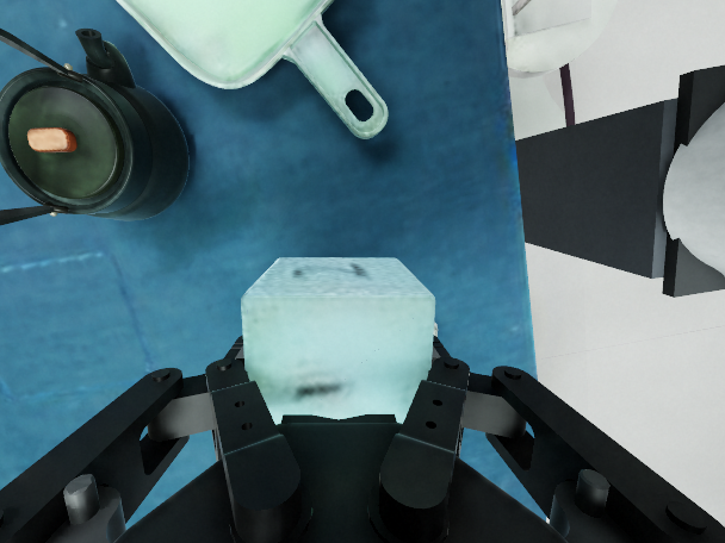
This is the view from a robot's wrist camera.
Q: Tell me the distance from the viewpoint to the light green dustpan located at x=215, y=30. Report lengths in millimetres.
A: Approx. 206 millimetres
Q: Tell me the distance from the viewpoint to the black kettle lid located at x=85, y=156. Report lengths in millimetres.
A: Approx. 165 millimetres
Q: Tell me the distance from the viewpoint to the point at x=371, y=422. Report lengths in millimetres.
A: Approx. 85 millimetres
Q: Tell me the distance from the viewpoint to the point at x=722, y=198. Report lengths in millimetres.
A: Approx. 233 millimetres
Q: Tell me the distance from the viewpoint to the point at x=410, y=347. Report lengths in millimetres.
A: Approx. 114 millimetres
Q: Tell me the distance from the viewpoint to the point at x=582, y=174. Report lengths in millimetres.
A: Approx. 338 millimetres
